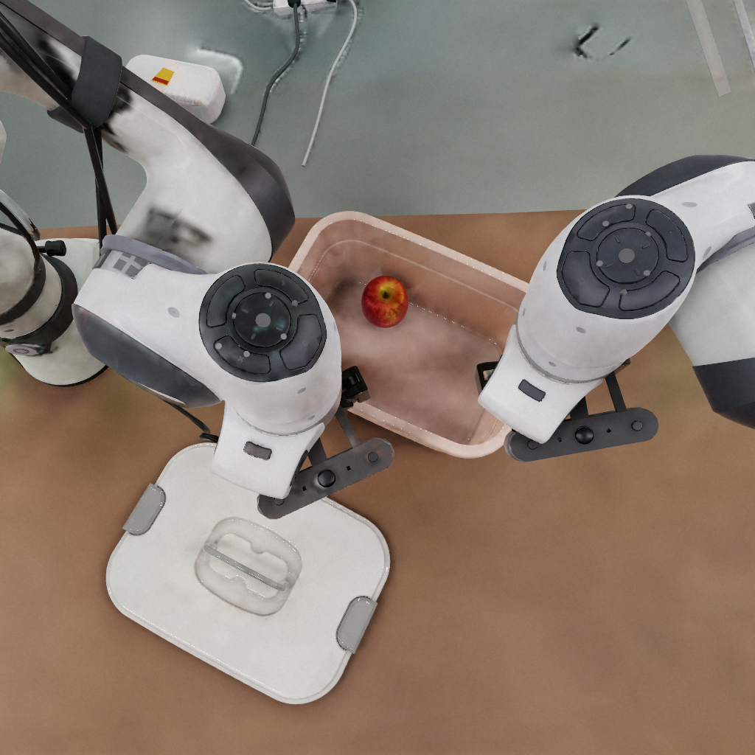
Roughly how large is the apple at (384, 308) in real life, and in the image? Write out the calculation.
Real size ~ 7.3 cm
Edges: (384, 275), (384, 328)
Apparent size = 328 - 275 = 53 px
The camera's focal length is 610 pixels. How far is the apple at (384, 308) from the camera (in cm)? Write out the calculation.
Distance = focal length * real size / apparent size = 610 * 7.3 / 53 = 84.0 cm
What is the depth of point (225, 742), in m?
0.737
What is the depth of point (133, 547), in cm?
77.6
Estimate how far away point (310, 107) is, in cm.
187.1
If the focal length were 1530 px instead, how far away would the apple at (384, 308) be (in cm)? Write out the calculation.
Distance = focal length * real size / apparent size = 1530 * 7.3 / 53 = 210.7 cm
